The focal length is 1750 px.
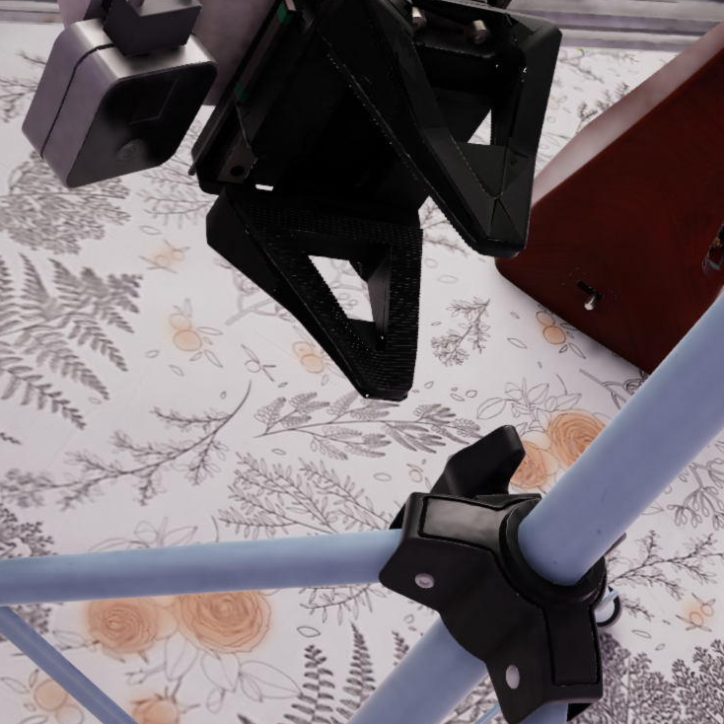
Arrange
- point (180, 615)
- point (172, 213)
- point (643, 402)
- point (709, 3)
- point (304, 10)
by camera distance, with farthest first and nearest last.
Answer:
point (709, 3)
point (172, 213)
point (180, 615)
point (304, 10)
point (643, 402)

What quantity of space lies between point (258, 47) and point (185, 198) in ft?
1.016

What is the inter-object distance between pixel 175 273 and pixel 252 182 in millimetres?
235

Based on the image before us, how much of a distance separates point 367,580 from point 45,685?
9.16 inches

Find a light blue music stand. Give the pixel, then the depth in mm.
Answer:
[526, 587], 402 mm

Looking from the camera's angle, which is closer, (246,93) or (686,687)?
(246,93)

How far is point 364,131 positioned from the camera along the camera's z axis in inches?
20.37

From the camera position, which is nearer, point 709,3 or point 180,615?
point 180,615

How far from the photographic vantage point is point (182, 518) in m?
0.687

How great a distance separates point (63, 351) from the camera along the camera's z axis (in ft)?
2.342

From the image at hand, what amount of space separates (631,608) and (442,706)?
1.055 feet

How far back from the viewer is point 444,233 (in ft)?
2.811

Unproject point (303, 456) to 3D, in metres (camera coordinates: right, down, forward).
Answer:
(-0.025, 0.039, 0.732)

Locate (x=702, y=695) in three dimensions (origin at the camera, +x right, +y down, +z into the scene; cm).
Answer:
(14.4, 14.1, 74.1)

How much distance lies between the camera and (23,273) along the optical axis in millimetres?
731

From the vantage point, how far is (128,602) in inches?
25.72

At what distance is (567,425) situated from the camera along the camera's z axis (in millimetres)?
809

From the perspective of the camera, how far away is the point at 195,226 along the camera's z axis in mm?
789
